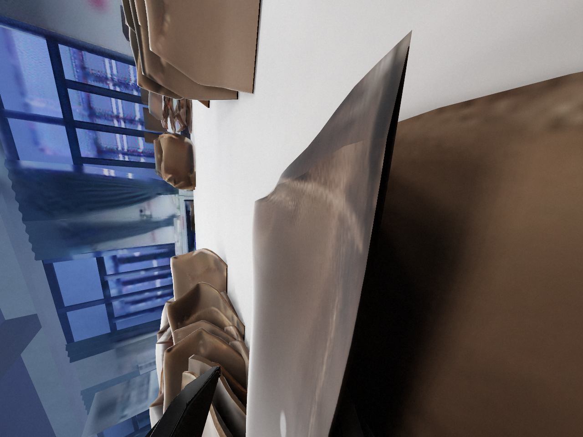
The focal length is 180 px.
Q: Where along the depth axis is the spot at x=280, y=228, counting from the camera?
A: Around 7.7 inches
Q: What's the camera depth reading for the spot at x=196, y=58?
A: Around 15.2 inches
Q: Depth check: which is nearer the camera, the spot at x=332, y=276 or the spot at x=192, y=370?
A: The spot at x=332, y=276
